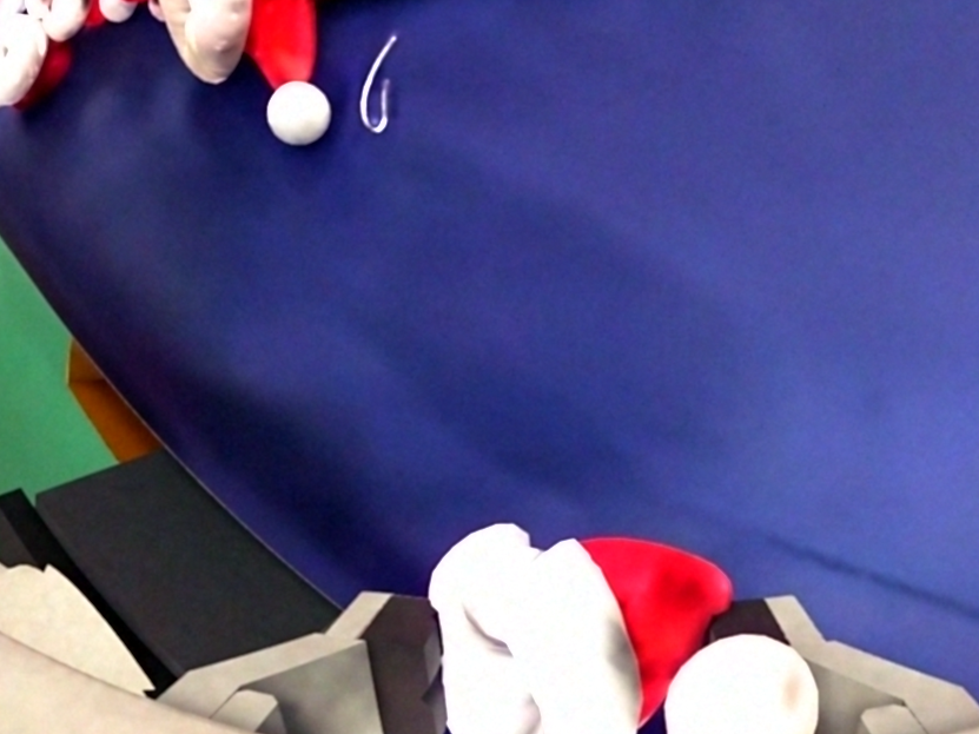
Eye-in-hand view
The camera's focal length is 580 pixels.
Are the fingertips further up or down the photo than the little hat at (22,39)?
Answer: Down
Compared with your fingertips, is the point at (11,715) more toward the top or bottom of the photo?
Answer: Bottom
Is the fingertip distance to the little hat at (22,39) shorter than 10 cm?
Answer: No
